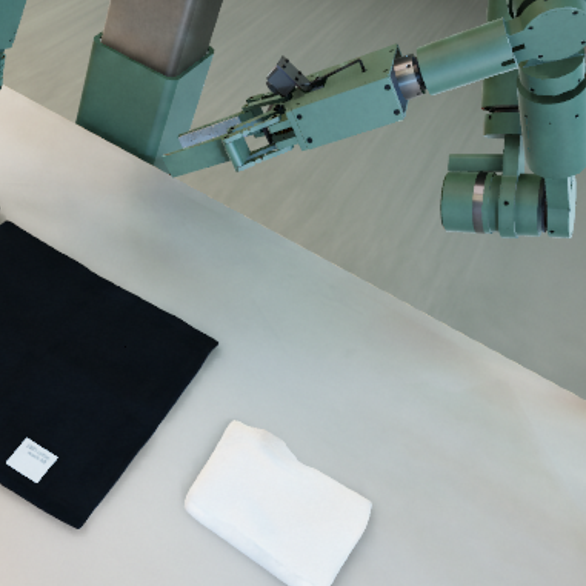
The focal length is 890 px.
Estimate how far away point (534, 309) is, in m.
2.529
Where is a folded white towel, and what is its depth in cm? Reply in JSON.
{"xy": [311, 549], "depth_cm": 87.3}
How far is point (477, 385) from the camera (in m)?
1.132
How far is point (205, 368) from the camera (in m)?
1.035
